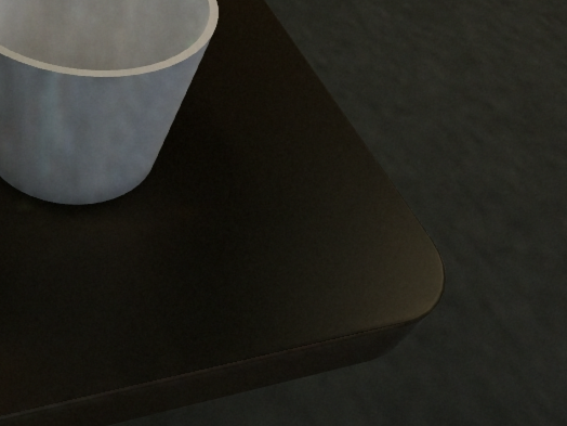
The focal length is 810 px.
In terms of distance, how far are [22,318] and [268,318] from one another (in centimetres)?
5.5

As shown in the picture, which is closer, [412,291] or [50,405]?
[50,405]

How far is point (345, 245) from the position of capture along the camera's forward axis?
0.676 feet

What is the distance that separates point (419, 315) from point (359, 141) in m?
0.061

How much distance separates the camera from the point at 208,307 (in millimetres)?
182

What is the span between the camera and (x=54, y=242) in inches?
7.21

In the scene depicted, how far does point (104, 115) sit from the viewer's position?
166 millimetres

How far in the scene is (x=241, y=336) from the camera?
0.588ft

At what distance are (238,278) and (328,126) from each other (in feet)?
0.218

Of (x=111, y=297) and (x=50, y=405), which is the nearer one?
(x=50, y=405)

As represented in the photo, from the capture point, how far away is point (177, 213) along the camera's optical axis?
0.199 m

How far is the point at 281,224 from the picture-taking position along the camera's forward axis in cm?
20.5

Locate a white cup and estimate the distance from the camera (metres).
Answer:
(102, 104), 0.163 metres

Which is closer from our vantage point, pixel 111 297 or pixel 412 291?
pixel 111 297

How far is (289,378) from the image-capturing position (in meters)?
0.194

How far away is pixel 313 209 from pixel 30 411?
90 millimetres

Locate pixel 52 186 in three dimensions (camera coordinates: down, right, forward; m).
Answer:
(-0.006, -0.054, 0.185)

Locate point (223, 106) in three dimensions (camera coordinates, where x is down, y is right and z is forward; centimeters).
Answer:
(-3.1, -1.7, 23.1)
